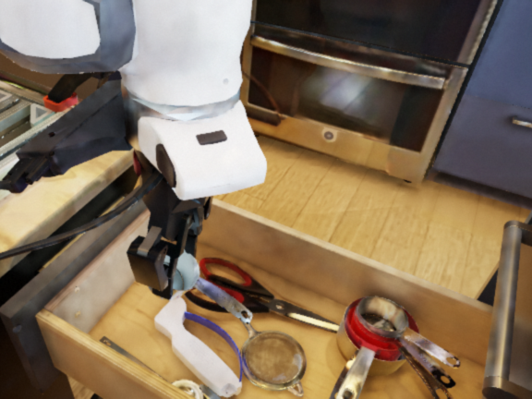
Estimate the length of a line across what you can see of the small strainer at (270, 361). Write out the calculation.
Real size ~ 7.2 cm
Edge pixels: (265, 389), (277, 330)
Size in the image = sqrt((277 - 265)**2 + (389 - 330)**2) = 60 px
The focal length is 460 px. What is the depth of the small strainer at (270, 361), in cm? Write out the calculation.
Depth = focal length * real size / size in the image = 460 * 7.2 / 60 = 55.2 cm
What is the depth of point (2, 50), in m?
0.282
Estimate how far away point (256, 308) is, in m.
0.580
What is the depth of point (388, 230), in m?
1.581
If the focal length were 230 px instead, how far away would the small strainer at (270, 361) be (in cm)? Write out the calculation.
Depth = focal length * real size / size in the image = 230 * 7.2 / 60 = 27.6 cm
